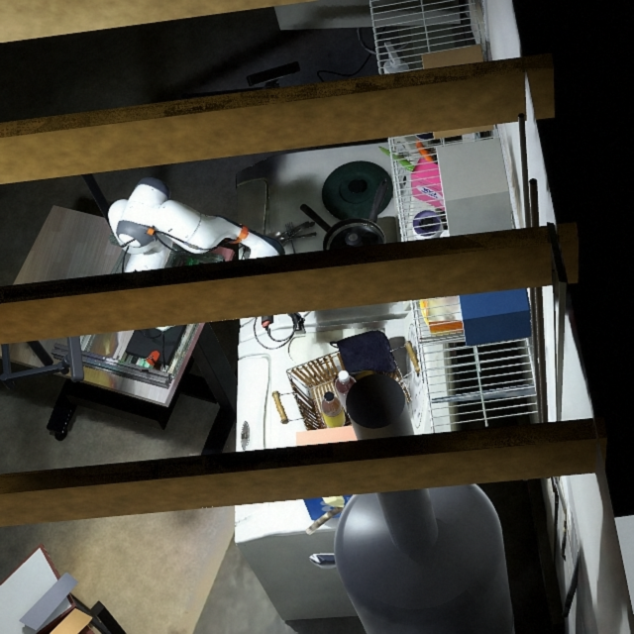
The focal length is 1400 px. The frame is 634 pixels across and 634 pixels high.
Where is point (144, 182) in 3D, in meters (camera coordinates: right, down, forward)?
(-0.509, -0.395, 4.122)

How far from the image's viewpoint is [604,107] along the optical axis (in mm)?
2820

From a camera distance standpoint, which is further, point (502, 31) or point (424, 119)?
point (502, 31)

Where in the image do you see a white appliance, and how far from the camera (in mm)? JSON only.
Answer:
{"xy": [248, 424], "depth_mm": 4463}

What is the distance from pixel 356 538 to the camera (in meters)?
3.273

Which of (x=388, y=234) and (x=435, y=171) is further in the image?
(x=388, y=234)

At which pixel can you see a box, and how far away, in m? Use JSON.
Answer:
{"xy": [478, 172], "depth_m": 3.648}

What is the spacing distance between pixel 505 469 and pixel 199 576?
2.787 meters

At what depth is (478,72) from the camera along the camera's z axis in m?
2.872

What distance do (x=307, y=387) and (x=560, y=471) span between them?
1.890m

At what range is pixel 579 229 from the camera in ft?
11.027

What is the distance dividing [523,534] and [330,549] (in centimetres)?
97.8

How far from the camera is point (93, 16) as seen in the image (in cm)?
326.6

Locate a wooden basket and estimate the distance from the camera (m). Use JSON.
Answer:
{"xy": [284, 421], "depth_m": 4.239}

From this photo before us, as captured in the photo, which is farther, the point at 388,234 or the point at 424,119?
the point at 388,234

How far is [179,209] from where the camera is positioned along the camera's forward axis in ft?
13.308

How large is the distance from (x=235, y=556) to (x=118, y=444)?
26.62 inches

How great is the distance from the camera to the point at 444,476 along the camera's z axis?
2608 mm

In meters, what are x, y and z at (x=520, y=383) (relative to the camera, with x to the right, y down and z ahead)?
(0.747, 0.245, 5.140)

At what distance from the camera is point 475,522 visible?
10.654ft
